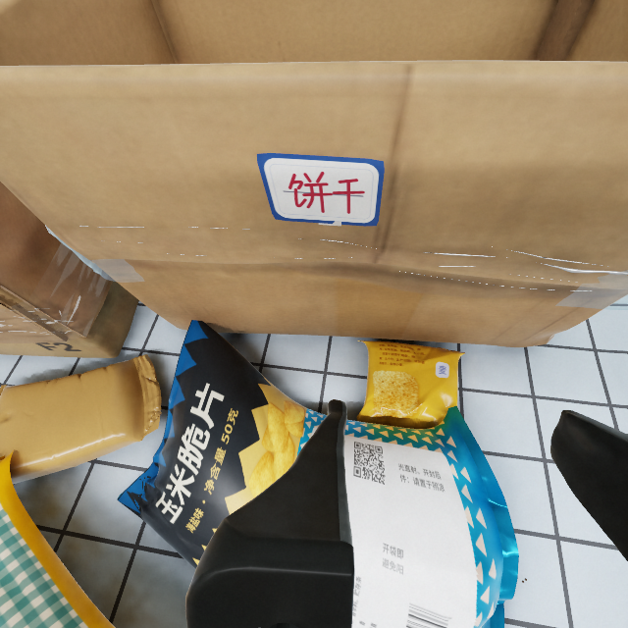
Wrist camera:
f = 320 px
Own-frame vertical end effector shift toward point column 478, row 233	Up
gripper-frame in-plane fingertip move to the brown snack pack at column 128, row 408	Left by 17.2 centimetres and down by 4.5 centimetres
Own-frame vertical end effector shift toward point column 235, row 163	Up
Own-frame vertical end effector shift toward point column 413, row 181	Up
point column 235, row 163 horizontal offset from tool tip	Left by 7.4 centimetres
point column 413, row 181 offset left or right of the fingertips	Left by 1.8 centimetres
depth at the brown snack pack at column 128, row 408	20.5 centimetres
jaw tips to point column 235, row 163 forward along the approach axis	0.5 centimetres
